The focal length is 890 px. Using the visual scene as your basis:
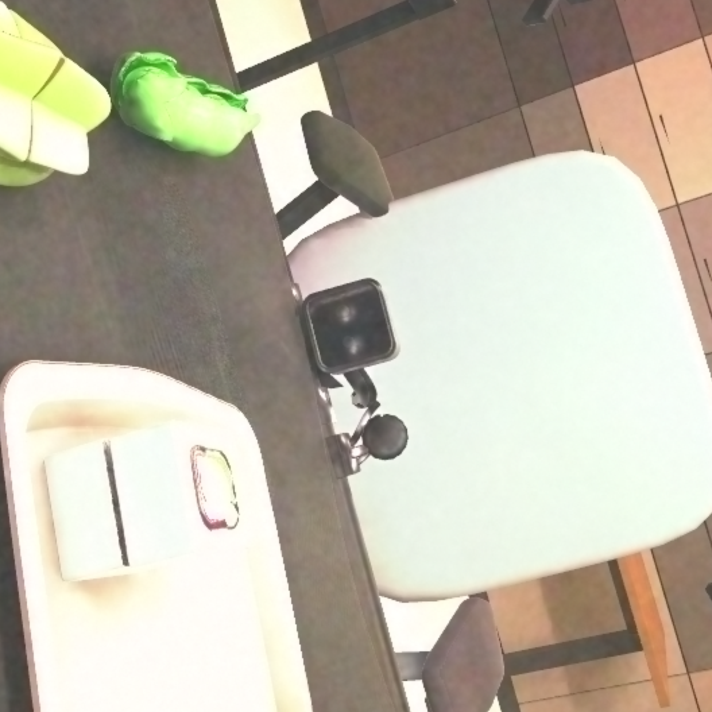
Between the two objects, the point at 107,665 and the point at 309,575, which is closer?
the point at 107,665

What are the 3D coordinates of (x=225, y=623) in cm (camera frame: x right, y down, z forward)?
(-4.8, 9.8, 32.6)

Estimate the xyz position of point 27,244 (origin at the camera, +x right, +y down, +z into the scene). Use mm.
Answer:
(-105, -35, 289)

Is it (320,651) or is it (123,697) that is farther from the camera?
(320,651)

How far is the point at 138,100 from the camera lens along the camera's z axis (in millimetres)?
354

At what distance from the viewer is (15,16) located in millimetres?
264

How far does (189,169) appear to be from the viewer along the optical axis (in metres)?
0.423

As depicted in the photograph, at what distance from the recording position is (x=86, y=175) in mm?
335

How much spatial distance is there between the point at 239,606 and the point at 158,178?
18.4 cm

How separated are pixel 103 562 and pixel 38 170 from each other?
0.399 feet

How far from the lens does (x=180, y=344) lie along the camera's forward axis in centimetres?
36.4

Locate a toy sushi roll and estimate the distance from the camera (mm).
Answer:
[184,473], 244 mm

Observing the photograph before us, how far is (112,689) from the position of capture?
25.7 centimetres

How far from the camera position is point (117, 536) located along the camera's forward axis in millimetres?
247

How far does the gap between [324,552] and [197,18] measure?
11.54 inches

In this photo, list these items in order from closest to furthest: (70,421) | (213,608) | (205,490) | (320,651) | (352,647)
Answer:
1. (205,490)
2. (70,421)
3. (213,608)
4. (320,651)
5. (352,647)

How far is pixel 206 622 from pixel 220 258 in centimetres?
18.0

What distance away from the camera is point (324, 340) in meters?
0.493
